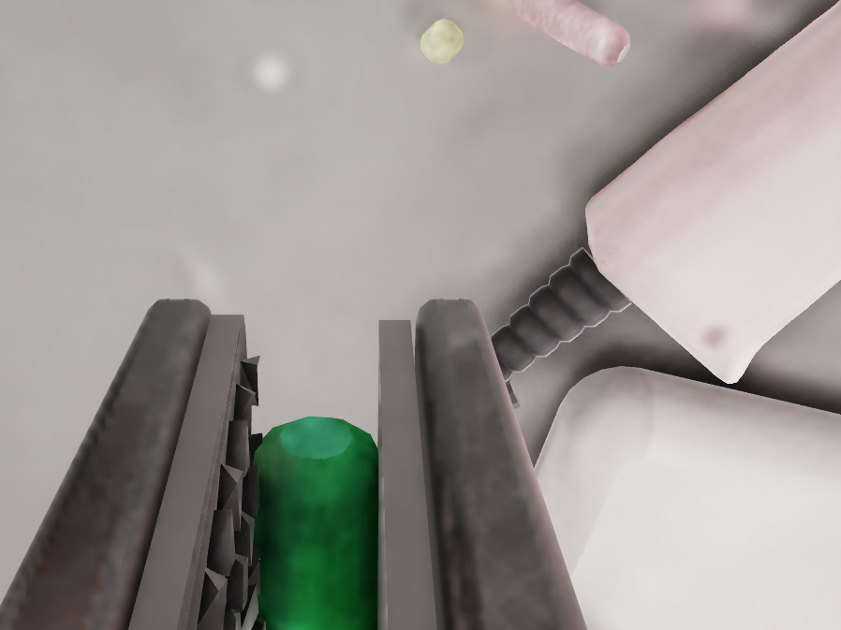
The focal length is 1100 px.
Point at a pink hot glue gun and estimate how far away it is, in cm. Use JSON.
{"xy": [683, 214], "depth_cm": 13.7}
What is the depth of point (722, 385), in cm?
17.3
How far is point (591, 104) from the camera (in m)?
0.152
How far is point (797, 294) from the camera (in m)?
0.140
